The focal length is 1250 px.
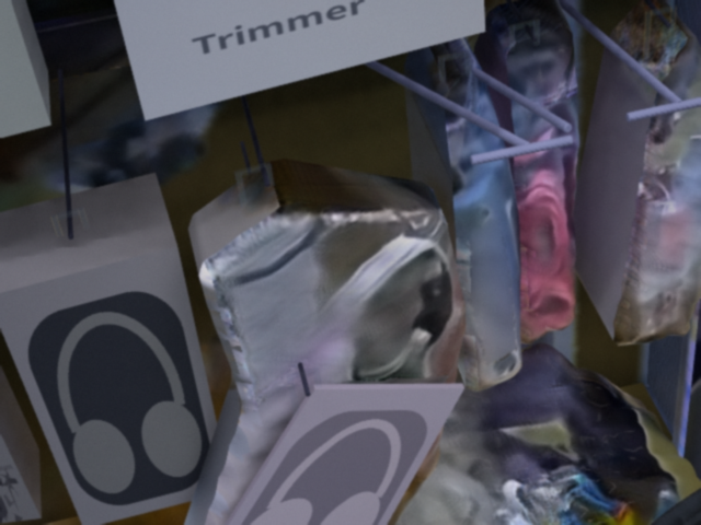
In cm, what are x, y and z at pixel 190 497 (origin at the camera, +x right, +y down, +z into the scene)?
(-10.3, 15.0, 80.2)

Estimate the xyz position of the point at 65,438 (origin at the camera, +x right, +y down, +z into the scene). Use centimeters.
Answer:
(-16.8, 10.3, 73.7)

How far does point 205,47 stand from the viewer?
1.784 feet

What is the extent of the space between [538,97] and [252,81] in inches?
8.82

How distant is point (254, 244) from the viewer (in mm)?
633

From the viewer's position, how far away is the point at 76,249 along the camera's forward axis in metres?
0.678

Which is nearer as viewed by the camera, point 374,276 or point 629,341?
point 374,276

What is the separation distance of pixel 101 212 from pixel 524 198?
245 mm

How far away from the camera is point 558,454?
3.264ft

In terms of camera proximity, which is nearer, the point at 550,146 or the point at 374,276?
the point at 550,146

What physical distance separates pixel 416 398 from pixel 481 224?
0.350ft

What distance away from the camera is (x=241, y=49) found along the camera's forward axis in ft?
1.799

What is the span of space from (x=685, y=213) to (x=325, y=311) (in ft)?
0.765

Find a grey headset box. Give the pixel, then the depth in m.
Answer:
[85,302], 0.678 m

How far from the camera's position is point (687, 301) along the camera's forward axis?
2.611ft

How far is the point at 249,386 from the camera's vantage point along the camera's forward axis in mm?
706

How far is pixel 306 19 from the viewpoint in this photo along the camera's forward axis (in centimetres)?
54.5

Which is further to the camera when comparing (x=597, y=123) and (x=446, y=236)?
(x=597, y=123)
